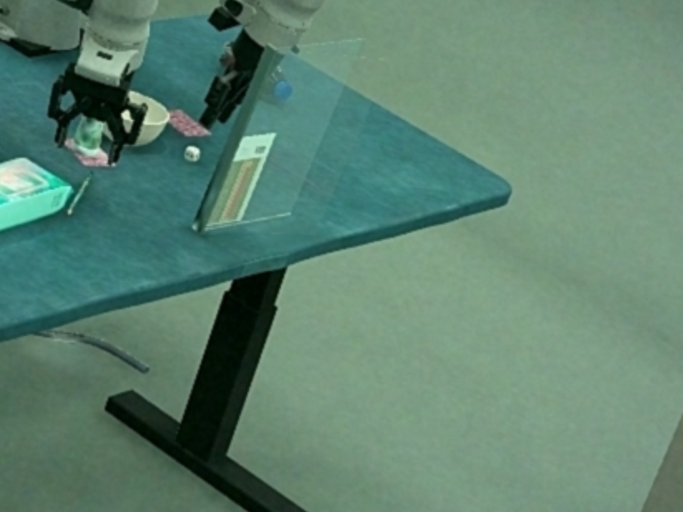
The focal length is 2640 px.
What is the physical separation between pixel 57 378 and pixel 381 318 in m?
0.904

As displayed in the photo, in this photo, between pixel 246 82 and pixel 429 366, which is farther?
pixel 429 366

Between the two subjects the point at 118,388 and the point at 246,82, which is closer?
the point at 246,82

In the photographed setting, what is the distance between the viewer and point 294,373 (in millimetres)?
5131

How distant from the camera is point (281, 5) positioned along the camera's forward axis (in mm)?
3875

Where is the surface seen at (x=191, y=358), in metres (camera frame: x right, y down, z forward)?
(-0.286, 0.196, 5.049)

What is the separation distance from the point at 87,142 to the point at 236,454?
3.405ft

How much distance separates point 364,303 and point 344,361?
29.7 centimetres

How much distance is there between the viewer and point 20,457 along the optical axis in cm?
451.7

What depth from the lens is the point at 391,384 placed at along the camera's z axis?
5.219m

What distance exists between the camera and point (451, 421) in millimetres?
5160

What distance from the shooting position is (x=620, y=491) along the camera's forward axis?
512.4 cm

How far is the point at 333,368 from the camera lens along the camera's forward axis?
520.3cm

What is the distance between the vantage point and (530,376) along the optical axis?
17.904 ft

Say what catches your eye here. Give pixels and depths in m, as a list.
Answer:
- wet wipes pack [39, 192]: 3.646 m
- clear file folder [284, 110]: 3.744 m

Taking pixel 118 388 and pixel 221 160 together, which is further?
pixel 118 388

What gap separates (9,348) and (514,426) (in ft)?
3.403

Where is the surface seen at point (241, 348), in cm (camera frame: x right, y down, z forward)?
(-17.2, 15.9, 455.2)
